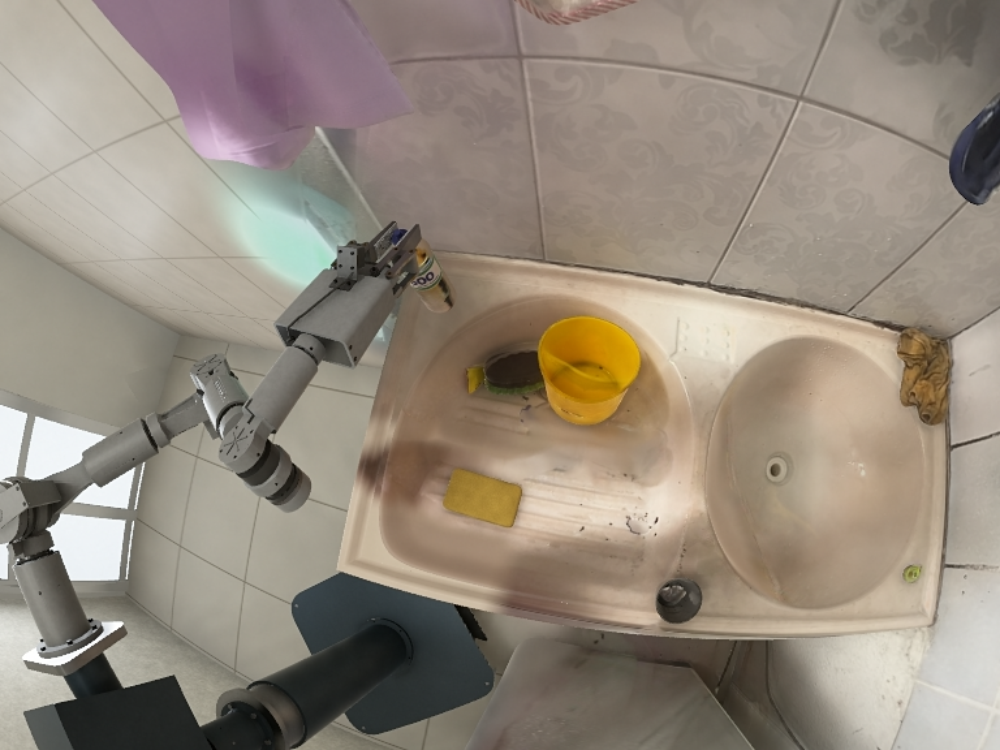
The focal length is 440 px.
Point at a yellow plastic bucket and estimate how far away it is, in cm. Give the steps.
Position in the image: (597, 365)
Endpoints: (589, 316), (589, 424)
Apparent size = 424 − 316 = 108 px
Real size ≈ 17.7 cm
Depth = focal length × real size / apparent size = 440 × 17.7 / 108 = 72.1 cm
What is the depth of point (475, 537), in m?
0.65
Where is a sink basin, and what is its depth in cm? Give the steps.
Position in the image: (593, 531)
Endpoints: (398, 416), (697, 476)
Apparent size = √((697 − 398)² + (476 − 416)²) = 305 px
Real size ≈ 47.6 cm
Depth = focal length × real size / apparent size = 440 × 47.6 / 305 = 68.7 cm
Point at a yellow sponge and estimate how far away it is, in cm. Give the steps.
Position in the image: (504, 505)
Endpoints: (448, 487), (518, 508)
Apparent size = √((518 − 448)² + (508 − 487)²) = 73 px
Real size ≈ 11.6 cm
Depth = focal length × real size / apparent size = 440 × 11.6 / 73 = 69.9 cm
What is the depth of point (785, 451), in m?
0.78
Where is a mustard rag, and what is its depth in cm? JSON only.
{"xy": [919, 358], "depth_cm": 52.5}
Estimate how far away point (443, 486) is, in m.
0.70
